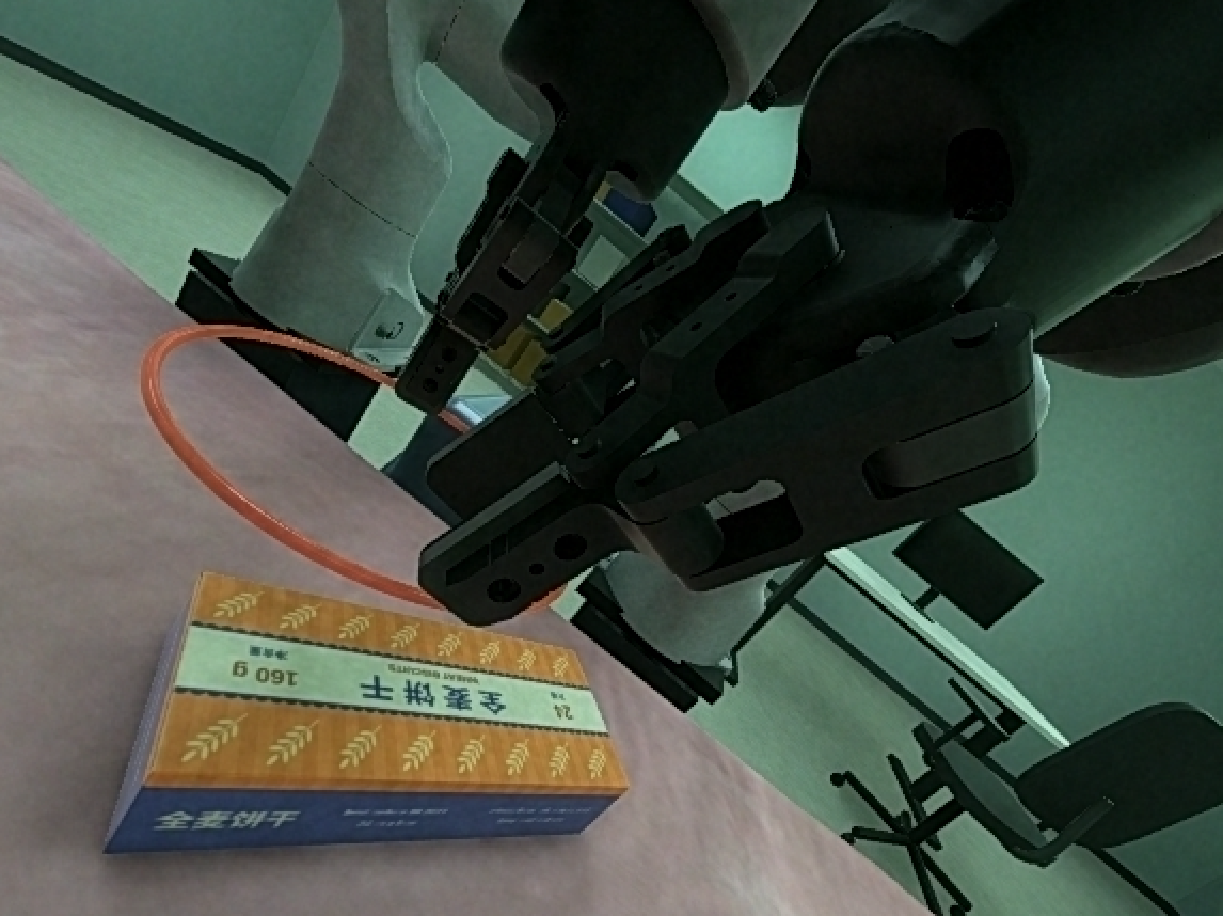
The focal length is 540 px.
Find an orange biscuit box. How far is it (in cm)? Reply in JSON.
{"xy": [357, 761], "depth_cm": 19.7}
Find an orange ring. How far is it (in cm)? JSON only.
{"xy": [242, 507], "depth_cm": 12.1}
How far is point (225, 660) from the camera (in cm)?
19.4
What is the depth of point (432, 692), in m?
0.244
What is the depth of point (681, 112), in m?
0.188
